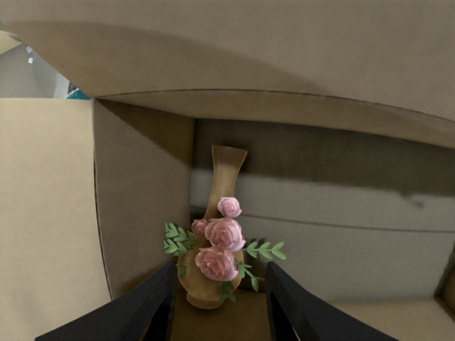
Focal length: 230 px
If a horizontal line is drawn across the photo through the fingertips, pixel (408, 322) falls below it.
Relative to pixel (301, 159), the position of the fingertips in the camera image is lower.
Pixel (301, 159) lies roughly 4 in from the fingertips.
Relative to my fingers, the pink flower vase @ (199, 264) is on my left.
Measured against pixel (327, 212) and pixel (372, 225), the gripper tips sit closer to pixel (327, 212).
